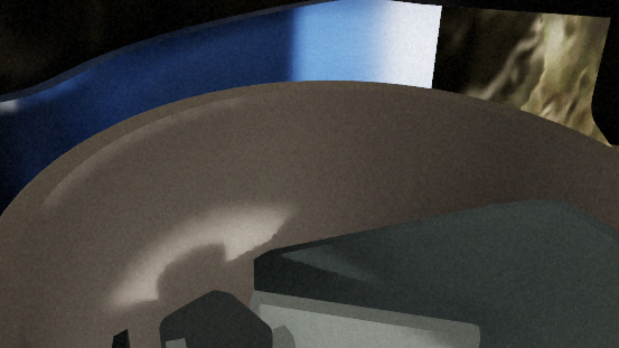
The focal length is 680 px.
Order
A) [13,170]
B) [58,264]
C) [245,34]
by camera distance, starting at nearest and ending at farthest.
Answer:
[58,264], [13,170], [245,34]

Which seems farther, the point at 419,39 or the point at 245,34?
the point at 419,39

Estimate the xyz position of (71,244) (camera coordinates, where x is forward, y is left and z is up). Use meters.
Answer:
(0.089, 0.031, -0.009)

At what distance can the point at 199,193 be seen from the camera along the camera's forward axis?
11.1 centimetres

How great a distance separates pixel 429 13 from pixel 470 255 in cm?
7.0

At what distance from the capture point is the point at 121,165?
9.6cm

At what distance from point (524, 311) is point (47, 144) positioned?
0.263 feet

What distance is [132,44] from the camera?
0.401ft

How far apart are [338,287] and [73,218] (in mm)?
51

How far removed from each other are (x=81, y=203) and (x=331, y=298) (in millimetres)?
52

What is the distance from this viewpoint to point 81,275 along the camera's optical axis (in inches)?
3.66

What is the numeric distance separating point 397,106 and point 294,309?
1.51 inches

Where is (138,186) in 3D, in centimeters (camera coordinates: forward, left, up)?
(10.1, 2.5, -0.2)

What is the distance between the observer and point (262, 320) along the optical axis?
0.378 feet

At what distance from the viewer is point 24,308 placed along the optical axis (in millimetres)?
74

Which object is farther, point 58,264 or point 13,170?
point 13,170

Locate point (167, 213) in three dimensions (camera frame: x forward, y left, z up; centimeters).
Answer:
(10.8, 2.3, -0.6)

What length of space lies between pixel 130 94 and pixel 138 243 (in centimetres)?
3.1

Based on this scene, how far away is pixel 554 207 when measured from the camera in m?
0.098

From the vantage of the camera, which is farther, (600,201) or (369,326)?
(369,326)

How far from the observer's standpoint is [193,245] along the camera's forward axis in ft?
0.378

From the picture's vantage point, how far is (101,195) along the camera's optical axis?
0.094 metres

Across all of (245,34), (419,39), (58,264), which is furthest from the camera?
(419,39)
